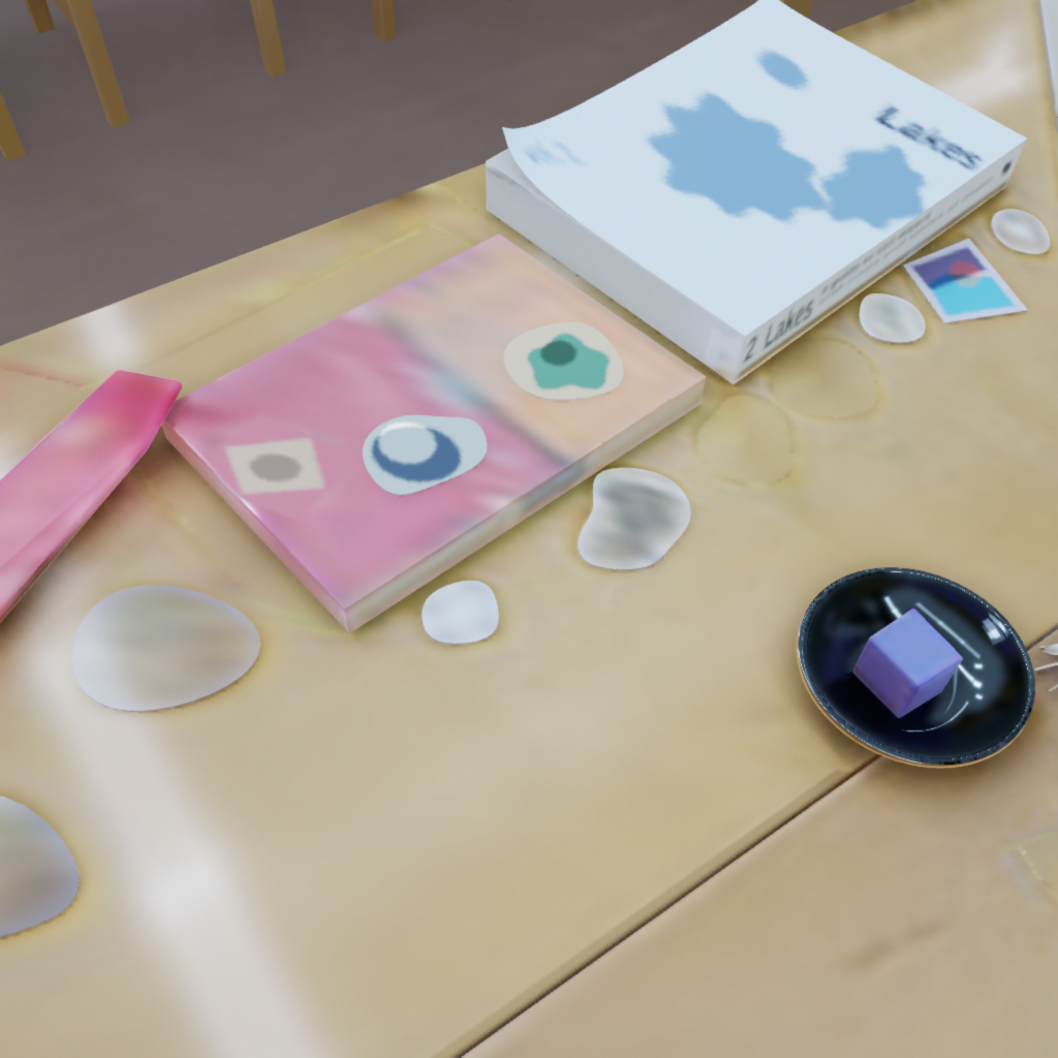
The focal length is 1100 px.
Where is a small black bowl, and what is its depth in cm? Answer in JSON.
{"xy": [952, 734], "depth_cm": 47.5}
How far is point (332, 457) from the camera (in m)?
0.546
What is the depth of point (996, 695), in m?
0.481
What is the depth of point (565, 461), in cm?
54.8
